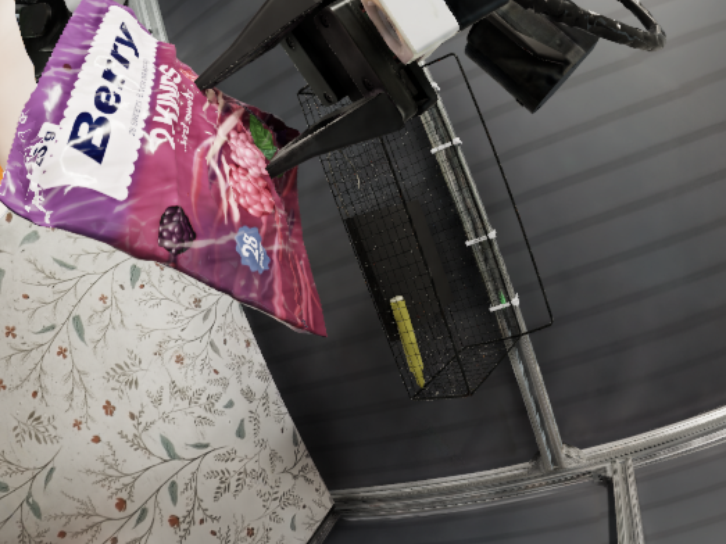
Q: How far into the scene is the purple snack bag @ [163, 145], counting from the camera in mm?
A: 166
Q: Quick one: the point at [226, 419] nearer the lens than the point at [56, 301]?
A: no
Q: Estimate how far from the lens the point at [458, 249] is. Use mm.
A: 593
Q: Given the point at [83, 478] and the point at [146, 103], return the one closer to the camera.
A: point at [146, 103]
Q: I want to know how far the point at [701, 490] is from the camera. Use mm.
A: 454
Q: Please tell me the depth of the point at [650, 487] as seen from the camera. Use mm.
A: 511
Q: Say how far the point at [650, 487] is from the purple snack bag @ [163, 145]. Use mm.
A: 657
